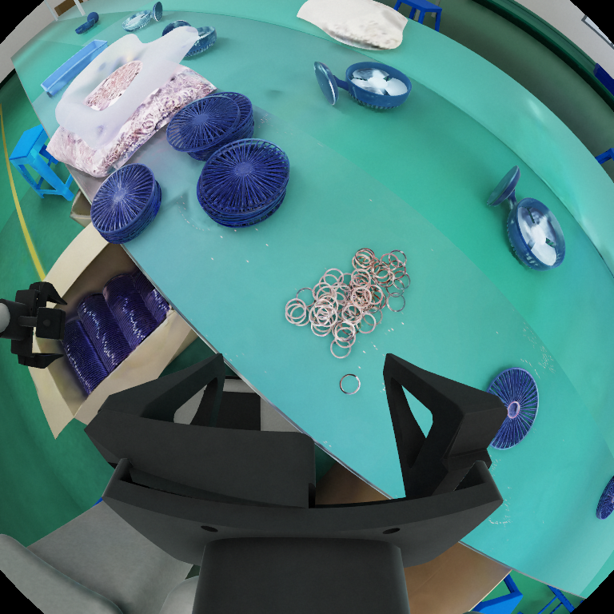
**Question:** depth of the dark blue spoked disc seen at column 124, row 192
**Answer:** I'd say 0.391 metres.

**Question:** How distant is the blue round fixture seen at column 522, row 233 from the dark blue spoked disc seen at column 124, row 192?
**Answer:** It's about 0.722 metres.

**Question:** How far away does the point at column 456, row 273 sit from the point where this was shot?
**Answer:** Maybe 0.418 metres.

**Question:** What is the depth value of the blue round fixture seen at column 522, row 233?
**Answer:** It's 0.391 metres away.

**Question:** Along the viewing direction, how far away is the point at column 349, row 535?
**Answer:** Approximately 0.045 metres.

**Question:** What's the z-distance of the point at column 536, row 218 from the camera?
**Answer:** The depth is 0.398 metres.

